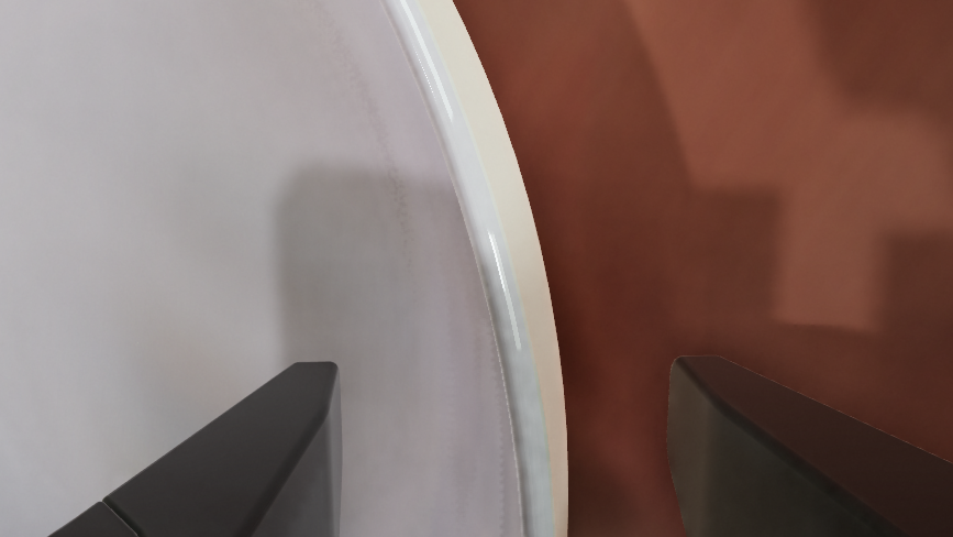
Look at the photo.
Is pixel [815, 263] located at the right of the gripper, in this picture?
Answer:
Yes
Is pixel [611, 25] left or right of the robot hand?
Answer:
Looks like right.
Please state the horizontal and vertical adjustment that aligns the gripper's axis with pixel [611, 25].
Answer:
Shift 0.012 m to the right and 0.033 m up.
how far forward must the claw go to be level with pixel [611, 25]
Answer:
That'd be 0.020 m.
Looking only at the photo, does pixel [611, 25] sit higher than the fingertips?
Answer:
Yes.
